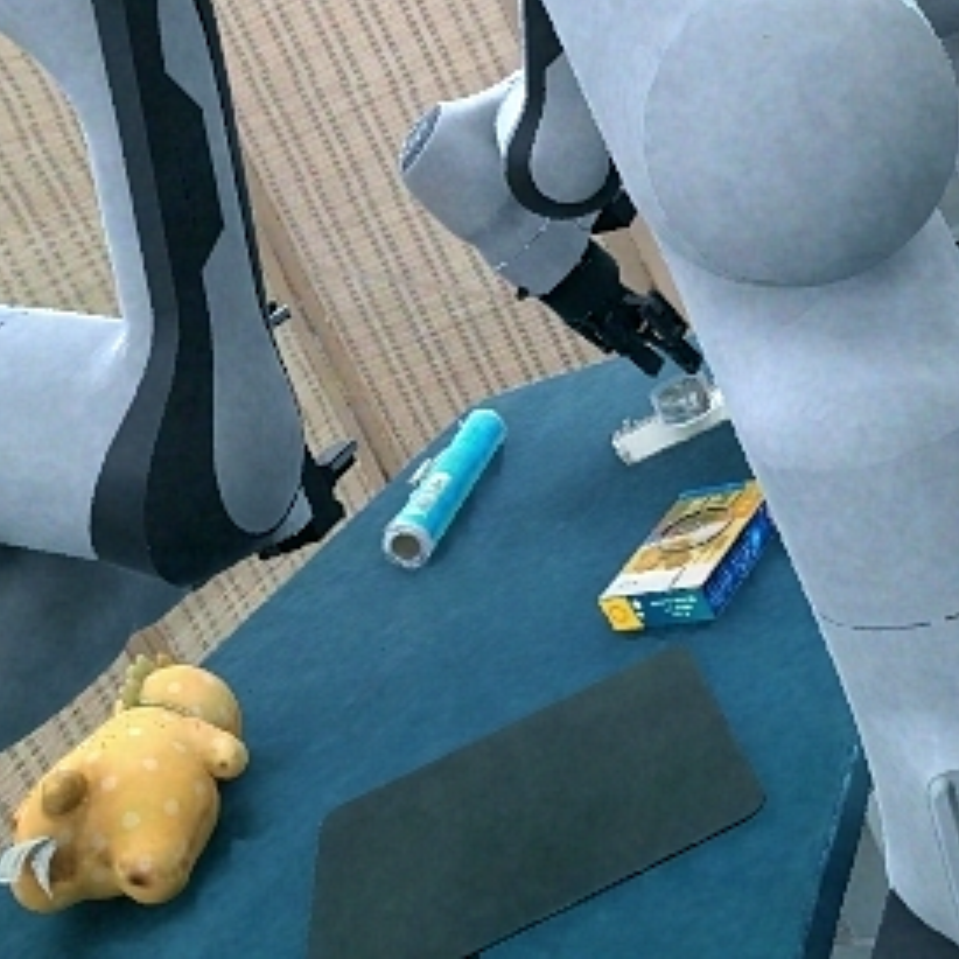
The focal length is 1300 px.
how long is the yellow plush toy actually, not in the image
I need it in millimetres. Format: JSON
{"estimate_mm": 178}

How wide is the yellow plush toy, for grasping purposes? I need it in millimetres. Format: JSON
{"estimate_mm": 110}

How far does the colourful box at [708, 582] lie from the point of view of this shot? I need it in millimetres. Format: JSON
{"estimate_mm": 869}

